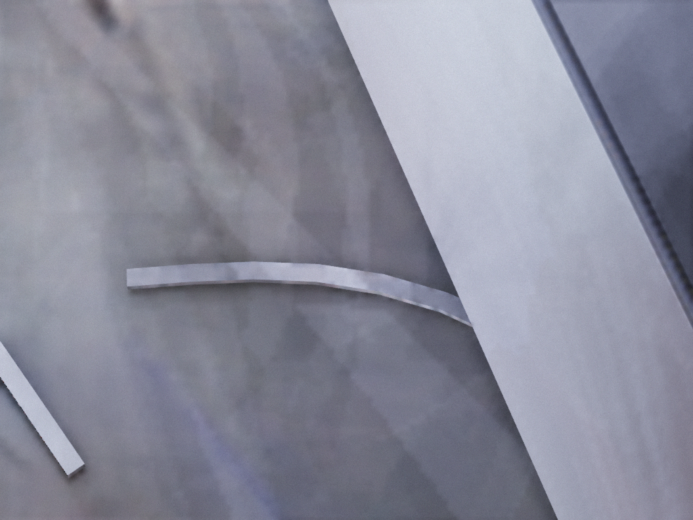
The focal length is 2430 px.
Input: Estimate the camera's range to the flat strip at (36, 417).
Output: approximately 0.711m
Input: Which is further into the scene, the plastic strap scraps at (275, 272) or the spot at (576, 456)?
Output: the plastic strap scraps at (275, 272)
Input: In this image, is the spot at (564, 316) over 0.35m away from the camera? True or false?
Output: true
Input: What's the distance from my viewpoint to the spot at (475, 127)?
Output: approximately 0.579m
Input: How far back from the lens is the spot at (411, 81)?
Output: approximately 0.641m
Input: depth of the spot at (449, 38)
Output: approximately 0.572m
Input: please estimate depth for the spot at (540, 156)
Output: approximately 0.521m
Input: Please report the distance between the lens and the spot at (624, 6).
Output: approximately 0.477m
